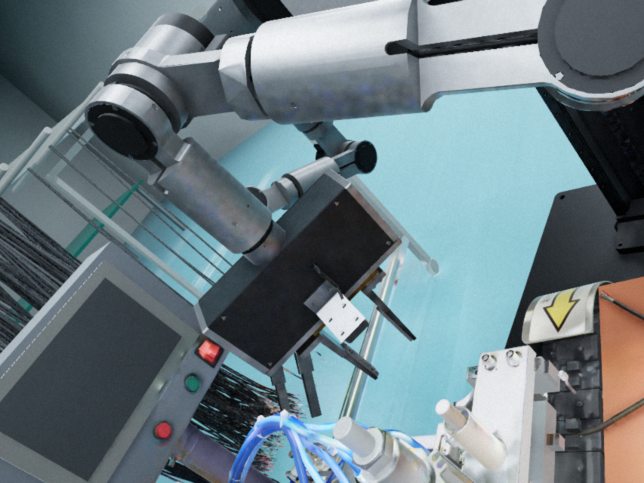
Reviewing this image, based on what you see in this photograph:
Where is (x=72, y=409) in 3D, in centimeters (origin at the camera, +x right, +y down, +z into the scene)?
(-23.4, 15.8, 49.5)

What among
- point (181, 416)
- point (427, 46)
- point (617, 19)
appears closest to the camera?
point (617, 19)

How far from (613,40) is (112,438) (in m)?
0.524

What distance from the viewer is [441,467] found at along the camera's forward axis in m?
0.263

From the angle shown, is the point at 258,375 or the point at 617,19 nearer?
the point at 617,19

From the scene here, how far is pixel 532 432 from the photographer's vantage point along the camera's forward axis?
14.12 inches

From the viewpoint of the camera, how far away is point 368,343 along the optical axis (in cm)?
142.7

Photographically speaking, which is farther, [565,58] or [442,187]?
[442,187]

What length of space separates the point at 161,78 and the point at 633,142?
75.1 centimetres

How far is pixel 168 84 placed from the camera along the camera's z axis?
0.333 metres

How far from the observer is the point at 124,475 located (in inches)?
20.18

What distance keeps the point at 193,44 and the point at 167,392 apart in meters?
0.374

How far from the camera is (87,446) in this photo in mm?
495

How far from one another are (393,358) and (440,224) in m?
0.614

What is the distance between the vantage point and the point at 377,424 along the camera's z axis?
149.5 centimetres

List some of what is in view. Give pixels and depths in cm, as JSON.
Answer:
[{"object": "light grey machine", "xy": [464, 450], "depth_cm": 37.8}, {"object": "hanging black cable bundles", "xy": [41, 262], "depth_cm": 68.4}]

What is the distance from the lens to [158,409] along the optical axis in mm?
553

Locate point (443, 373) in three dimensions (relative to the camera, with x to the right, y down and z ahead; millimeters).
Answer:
(348, 376, 1450)
